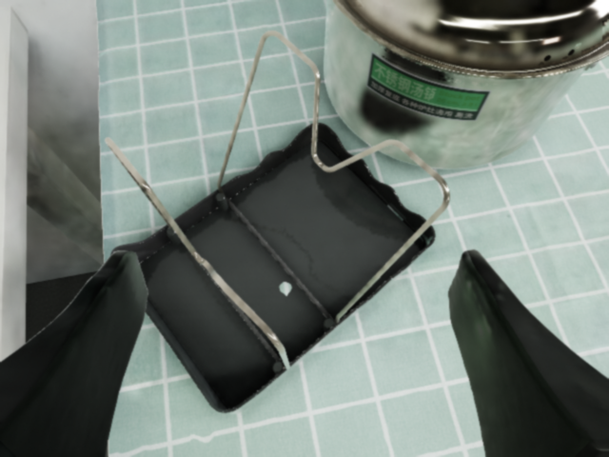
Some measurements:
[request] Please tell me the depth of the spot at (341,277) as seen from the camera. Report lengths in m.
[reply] 0.346 meters
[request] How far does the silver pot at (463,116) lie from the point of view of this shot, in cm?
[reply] 31.4 centimeters
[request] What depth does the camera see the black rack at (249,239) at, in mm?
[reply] 359 millimeters
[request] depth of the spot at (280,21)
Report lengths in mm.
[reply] 457 millimeters
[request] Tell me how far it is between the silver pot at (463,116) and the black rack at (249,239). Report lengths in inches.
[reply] 7.1 inches
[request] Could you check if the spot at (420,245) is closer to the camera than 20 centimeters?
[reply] no
